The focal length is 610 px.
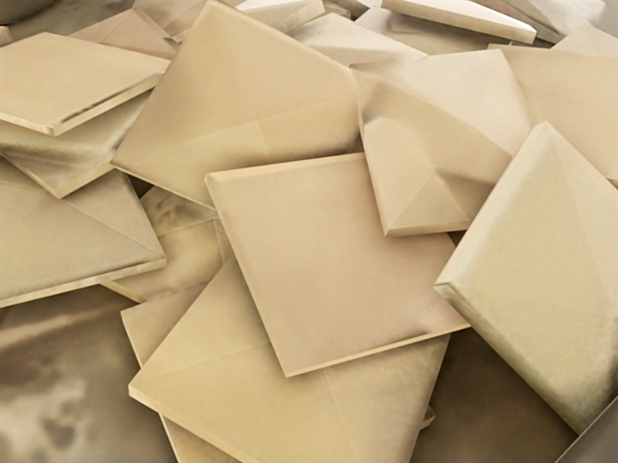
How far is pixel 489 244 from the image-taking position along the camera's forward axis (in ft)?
0.55

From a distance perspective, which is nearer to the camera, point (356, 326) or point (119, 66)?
point (356, 326)

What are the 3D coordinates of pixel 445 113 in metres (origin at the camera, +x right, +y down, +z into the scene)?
(0.047, -0.041, 0.210)

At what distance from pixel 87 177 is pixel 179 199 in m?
0.04

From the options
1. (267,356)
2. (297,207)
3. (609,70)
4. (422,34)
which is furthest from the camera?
(422,34)

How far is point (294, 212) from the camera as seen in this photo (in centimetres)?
18.7

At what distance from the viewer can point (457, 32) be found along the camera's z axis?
11.43 inches

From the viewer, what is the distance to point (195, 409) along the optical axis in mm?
156

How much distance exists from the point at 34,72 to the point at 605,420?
0.23 m

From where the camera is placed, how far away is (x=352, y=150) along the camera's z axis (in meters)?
0.25

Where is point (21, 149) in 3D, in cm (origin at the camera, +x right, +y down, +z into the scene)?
(-10.4, -3.0, 21.9)

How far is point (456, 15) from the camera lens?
0.27 m

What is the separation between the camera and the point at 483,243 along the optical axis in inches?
6.54

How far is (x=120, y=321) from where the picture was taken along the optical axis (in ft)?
0.67

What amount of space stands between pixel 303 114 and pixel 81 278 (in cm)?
9.1

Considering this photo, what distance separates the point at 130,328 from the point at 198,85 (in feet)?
0.28

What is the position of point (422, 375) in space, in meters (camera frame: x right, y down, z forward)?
(0.032, 0.041, 0.174)

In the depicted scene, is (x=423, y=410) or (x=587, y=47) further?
(x=587, y=47)

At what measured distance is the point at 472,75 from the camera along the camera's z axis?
0.23 meters

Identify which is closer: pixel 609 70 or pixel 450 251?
pixel 450 251

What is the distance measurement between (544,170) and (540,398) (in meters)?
0.07

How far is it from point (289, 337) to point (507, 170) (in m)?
0.08

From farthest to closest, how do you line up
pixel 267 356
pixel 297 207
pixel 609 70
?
1. pixel 609 70
2. pixel 297 207
3. pixel 267 356
